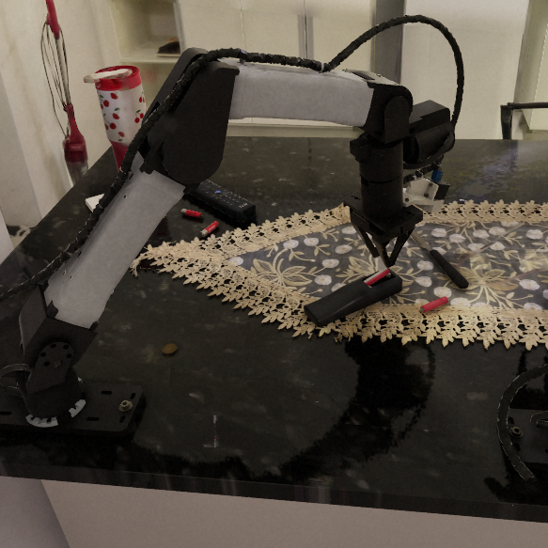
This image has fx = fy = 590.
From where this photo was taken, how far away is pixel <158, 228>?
107.2 cm
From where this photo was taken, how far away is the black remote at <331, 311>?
82.9 cm
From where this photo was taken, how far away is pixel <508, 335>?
79.0 cm
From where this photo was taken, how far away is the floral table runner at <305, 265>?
94.6 cm
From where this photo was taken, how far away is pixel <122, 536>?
127.7 cm
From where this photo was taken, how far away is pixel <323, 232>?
102.0 cm
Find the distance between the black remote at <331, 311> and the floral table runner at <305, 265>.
13.8 cm
